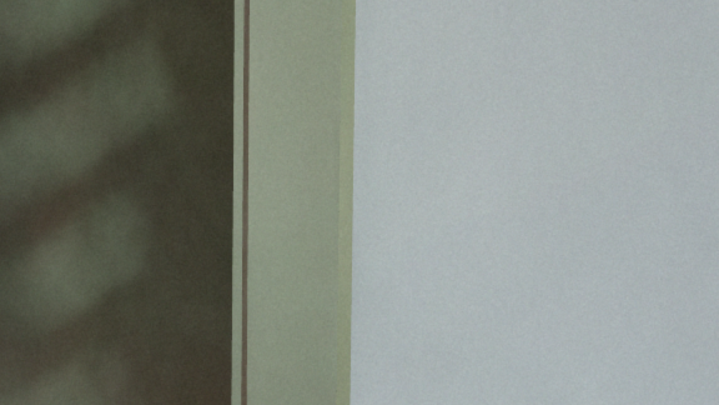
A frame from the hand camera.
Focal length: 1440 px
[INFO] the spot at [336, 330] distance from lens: 71 mm
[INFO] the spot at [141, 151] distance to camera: 154 mm
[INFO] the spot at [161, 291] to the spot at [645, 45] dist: 58 mm
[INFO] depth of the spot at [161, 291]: 154 mm
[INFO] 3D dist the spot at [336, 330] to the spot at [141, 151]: 86 mm
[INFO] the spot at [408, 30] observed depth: 155 mm
